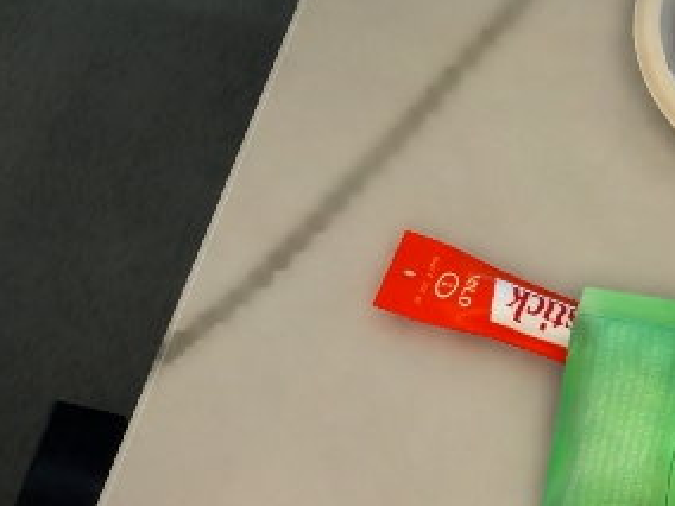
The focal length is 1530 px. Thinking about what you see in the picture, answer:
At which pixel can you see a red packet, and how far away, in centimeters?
[419, 291], 55.8 centimeters

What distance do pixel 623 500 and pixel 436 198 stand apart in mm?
139

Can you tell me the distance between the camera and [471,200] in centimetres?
58.1

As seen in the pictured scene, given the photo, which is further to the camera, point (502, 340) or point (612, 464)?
point (502, 340)

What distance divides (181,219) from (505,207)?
102.7cm

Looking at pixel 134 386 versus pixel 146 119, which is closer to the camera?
pixel 134 386

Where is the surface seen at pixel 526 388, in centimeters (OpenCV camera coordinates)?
(6.7, 4.8, 54.4)

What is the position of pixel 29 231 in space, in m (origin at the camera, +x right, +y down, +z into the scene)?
(-0.318, -0.022, 1.588)

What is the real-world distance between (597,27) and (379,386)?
177 millimetres

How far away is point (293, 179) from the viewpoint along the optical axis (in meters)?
0.591

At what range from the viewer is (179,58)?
1675mm

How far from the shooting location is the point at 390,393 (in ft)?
1.795

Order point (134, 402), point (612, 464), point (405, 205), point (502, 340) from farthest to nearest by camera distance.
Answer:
point (134, 402), point (405, 205), point (502, 340), point (612, 464)

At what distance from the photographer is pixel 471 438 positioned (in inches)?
21.13

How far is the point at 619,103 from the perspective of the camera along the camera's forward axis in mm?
596

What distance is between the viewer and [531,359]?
549mm

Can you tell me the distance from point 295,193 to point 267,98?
46 millimetres

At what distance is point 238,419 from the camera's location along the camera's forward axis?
547mm
